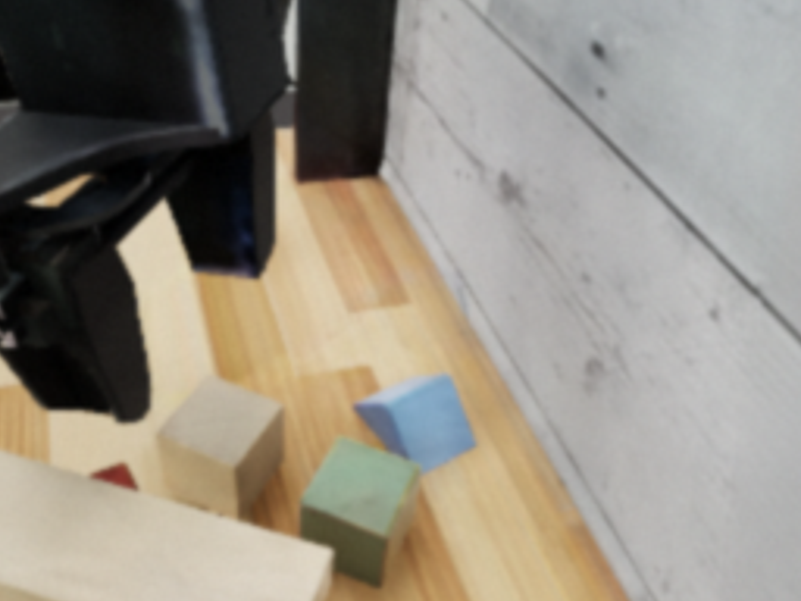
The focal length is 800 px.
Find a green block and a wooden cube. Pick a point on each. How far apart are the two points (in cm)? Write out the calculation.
Green block: pixel (358, 480), depth ≈ 24.4 cm
Wooden cube: pixel (211, 471), depth ≈ 25.0 cm
Offset across the image ≈ 4.6 cm
Depth offset = 25.0 − 24.4 = 0.6 cm
Distance = √(offset across the image² + depth offset²) = √(4.6² + 0.6²) = 4.6 cm
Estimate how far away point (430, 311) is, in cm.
35.2
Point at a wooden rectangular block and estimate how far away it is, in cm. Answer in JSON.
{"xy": [98, 583], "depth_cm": 16.4}
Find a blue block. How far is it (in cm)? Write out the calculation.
Pixel: (398, 411)
Opposite edges: (381, 442), (459, 403)
Apparent size = √((459 − 381)² + (442 − 403)²) = 87 px
Actual size ≈ 3.2 cm
Distance = focal length × actual size / apparent size = 800 × 3.2 / 87 = 29.4 cm
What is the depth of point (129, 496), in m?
0.181
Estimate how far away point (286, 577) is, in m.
0.169
